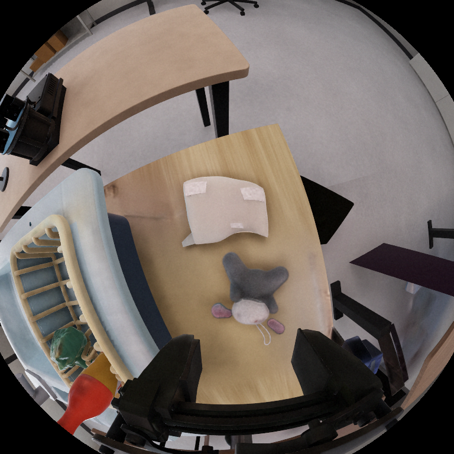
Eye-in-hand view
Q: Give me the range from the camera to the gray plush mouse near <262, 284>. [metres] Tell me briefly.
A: Around 0.149 m.
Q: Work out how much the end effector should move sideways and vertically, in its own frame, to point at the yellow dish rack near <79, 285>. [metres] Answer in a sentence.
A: The sideways and vertical offset from the gripper's axis to the yellow dish rack near <79, 285> is 0.103 m left and 0.028 m up.
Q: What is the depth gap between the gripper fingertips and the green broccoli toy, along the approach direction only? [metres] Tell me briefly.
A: Estimated 0.023 m.
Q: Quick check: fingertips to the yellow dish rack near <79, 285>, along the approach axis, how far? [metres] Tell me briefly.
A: 0.006 m along the approach axis.
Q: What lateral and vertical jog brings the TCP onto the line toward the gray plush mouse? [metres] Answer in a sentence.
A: The move is 0.021 m right and 0.014 m up.
